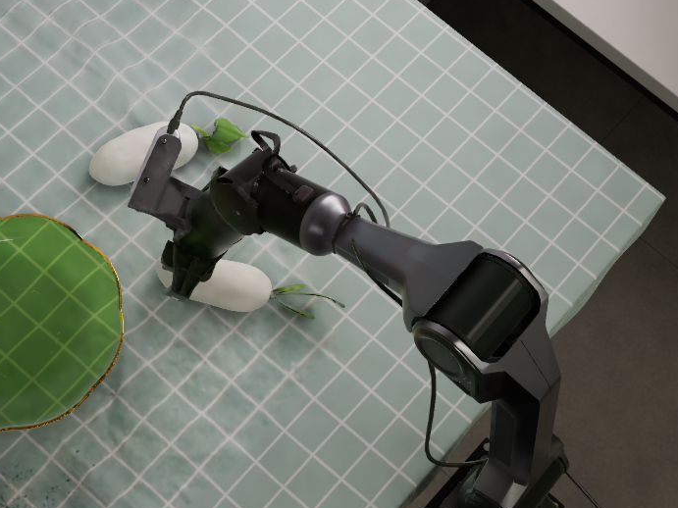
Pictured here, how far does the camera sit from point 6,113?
57.27 inches

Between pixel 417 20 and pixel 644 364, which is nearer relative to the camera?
pixel 417 20

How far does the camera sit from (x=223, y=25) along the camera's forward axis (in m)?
1.538

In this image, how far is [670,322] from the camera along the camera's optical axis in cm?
228.2

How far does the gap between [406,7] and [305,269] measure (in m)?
0.387

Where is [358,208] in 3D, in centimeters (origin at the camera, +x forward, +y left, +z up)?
(105.6, -1.7, 3.9)

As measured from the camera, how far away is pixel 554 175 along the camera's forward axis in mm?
1509

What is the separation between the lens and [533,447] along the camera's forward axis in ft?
3.547

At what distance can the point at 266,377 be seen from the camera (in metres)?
1.365

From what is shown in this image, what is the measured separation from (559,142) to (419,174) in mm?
183

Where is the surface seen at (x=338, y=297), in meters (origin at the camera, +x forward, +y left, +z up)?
(1.412, 0.001, -0.049)

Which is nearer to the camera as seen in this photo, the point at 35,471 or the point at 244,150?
the point at 35,471

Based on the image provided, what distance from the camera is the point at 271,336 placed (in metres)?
1.384

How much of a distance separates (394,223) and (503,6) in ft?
3.894

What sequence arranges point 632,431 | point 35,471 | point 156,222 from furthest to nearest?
point 632,431 > point 156,222 > point 35,471

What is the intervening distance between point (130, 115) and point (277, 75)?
186 millimetres

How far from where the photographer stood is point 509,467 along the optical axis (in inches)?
44.88

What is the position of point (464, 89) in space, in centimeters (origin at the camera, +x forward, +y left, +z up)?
(154.2, -15.5, 20.3)

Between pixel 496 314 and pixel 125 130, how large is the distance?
64.6 cm

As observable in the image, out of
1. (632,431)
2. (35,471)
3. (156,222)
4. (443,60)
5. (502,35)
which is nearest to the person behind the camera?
(35,471)

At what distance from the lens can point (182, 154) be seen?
1.419 meters

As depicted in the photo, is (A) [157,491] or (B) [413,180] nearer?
(A) [157,491]

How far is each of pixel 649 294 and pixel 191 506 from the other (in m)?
1.247
